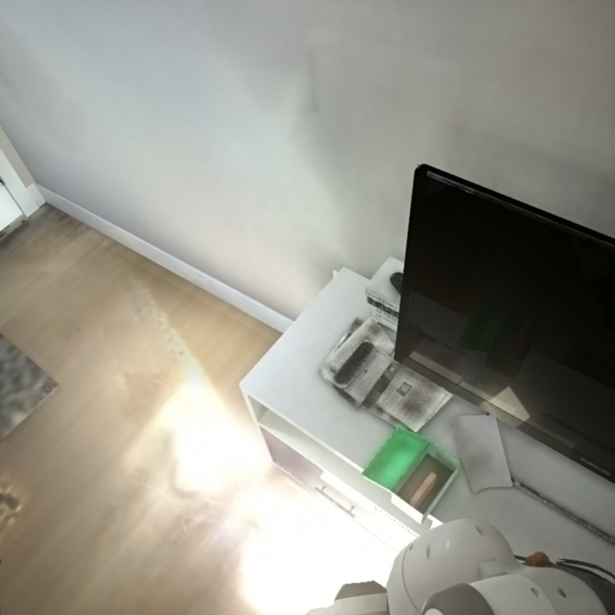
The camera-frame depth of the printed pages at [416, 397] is 133.8 centimetres.
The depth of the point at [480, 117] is 102.9 centimetres.
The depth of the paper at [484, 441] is 126.4 centimetres.
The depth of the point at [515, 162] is 105.4 centimetres.
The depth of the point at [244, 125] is 145.2 centimetres.
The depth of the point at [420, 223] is 100.2 centimetres.
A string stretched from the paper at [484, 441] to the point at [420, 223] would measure 54.6 centimetres.
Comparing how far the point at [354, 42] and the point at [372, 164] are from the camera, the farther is the point at [372, 164].
